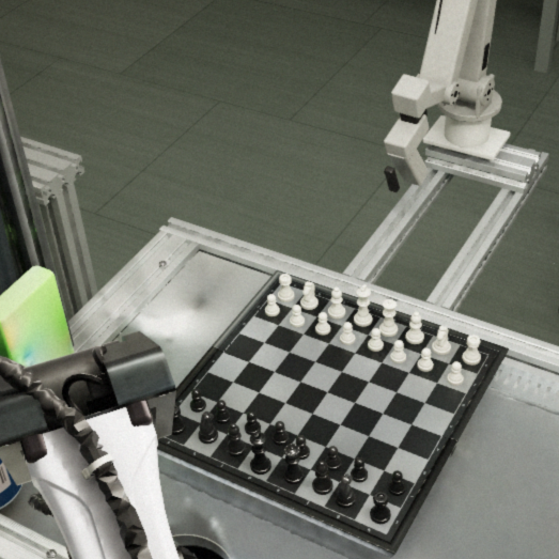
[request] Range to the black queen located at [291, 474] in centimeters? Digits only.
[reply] 97.1
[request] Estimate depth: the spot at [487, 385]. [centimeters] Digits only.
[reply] 105.6
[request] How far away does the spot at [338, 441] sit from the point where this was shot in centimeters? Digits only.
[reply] 101.1
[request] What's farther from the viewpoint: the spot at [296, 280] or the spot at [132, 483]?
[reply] spot at [296, 280]
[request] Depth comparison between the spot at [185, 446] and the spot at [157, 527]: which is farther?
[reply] spot at [185, 446]
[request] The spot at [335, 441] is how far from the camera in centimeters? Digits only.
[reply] 101.1
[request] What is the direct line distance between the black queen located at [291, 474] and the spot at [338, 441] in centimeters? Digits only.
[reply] 6.7
